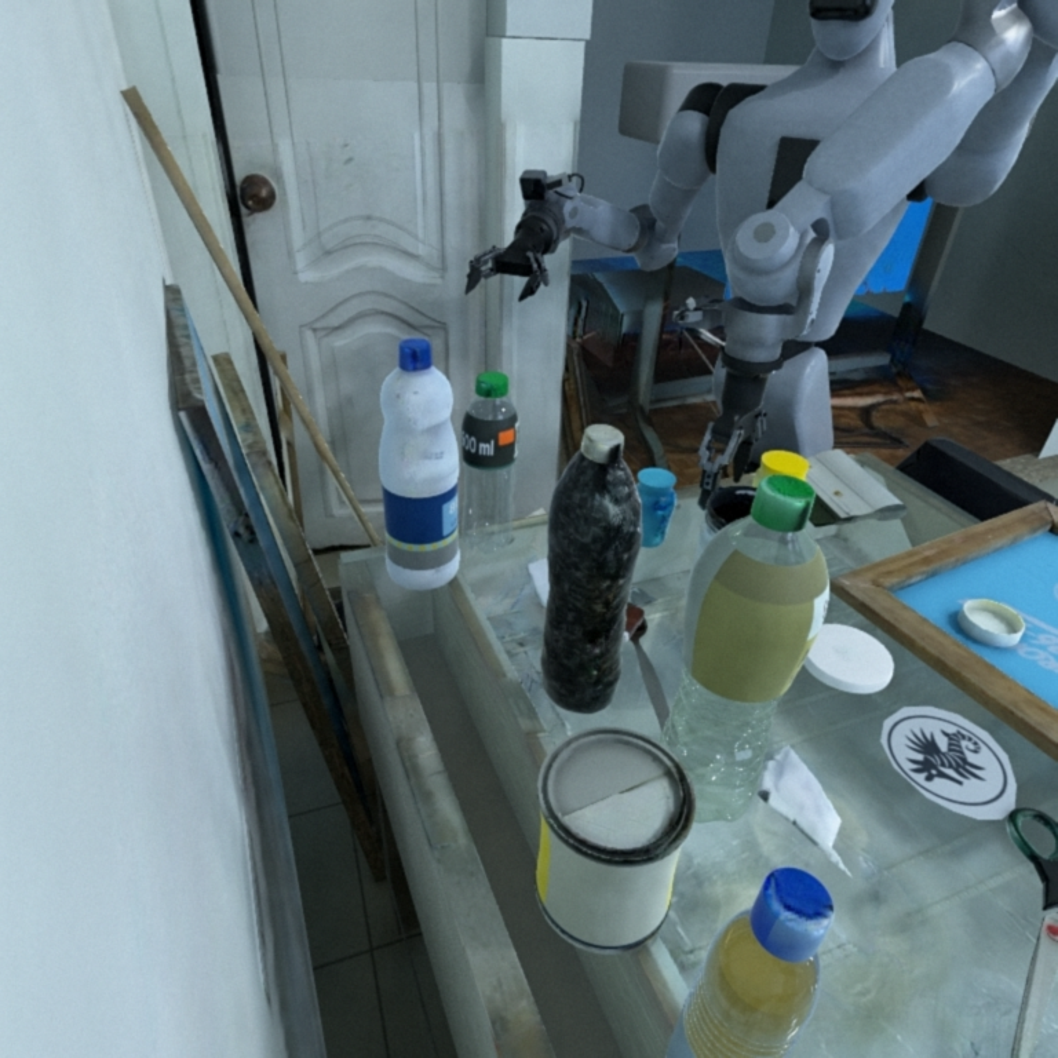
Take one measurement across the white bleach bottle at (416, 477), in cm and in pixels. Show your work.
Actual size ~ 7.6 cm
Endpoints: (380, 478), (457, 477)
Size in the image = sqrt((457 - 380)**2 + (478 - 477)**2) = 77 px
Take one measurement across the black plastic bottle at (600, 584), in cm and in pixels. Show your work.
Actual size ~ 6.7 cm
Endpoints: (548, 577), (630, 589)
Size in the image = sqrt((630 - 548)**2 + (589 - 577)**2) = 83 px
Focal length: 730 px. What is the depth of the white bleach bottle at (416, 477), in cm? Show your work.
Distance = focal length * actual size / size in the image = 730 * 7.6 / 77 = 72.1 cm
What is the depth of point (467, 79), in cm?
142.3
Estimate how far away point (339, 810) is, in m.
1.461
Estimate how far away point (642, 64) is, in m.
1.999
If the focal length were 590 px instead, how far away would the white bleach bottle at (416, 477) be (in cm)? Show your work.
Distance = focal length * actual size / size in the image = 590 * 7.6 / 77 = 58.2 cm
